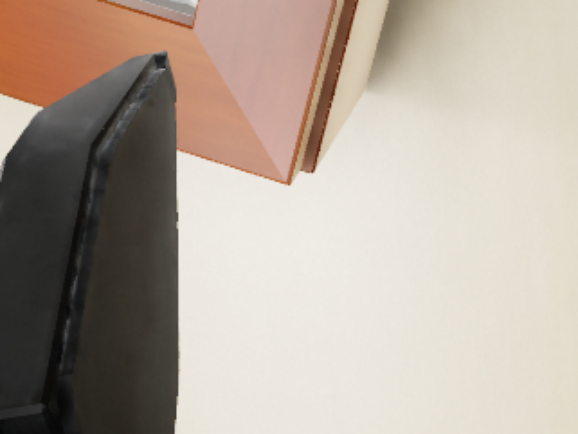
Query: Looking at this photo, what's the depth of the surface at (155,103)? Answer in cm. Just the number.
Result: 11.5
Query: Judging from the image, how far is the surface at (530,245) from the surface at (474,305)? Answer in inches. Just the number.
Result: 0.7
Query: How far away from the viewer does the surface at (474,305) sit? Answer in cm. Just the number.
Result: 27.2
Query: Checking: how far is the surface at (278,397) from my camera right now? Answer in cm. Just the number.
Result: 29.3
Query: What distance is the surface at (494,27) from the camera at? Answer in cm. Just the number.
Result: 24.7
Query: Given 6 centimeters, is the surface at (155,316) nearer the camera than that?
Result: no
